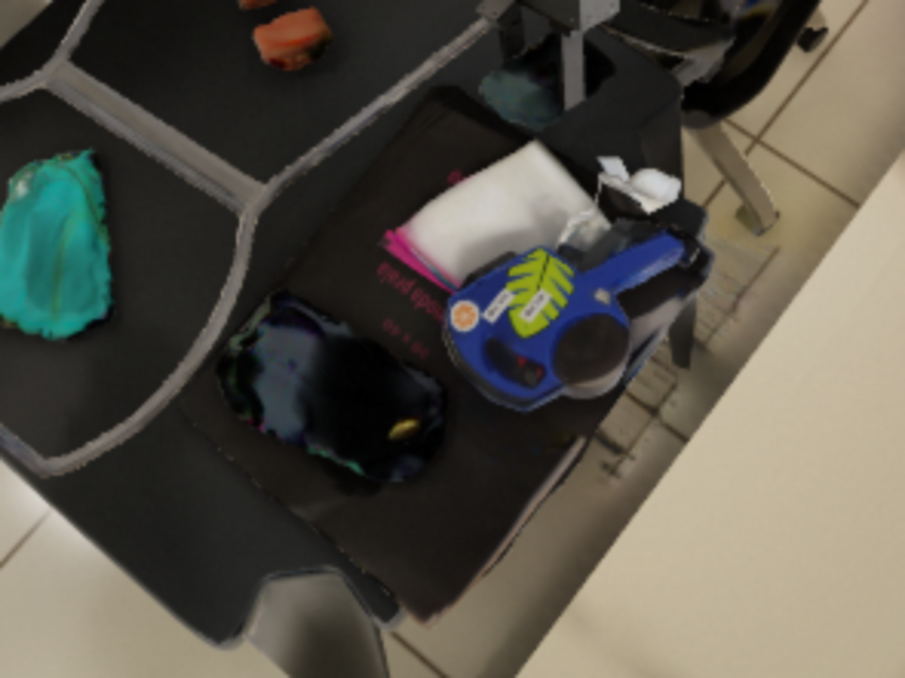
the glossy black garment at (388, 424) width (real): 4 inches
longest extent of the glossy black garment at (388, 424): 8 inches
real distance the glossy black garment at (388, 424) to the turquoise folded garment at (59, 246): 14 inches
measured depth of the turquoise folded garment at (59, 246): 48 inches
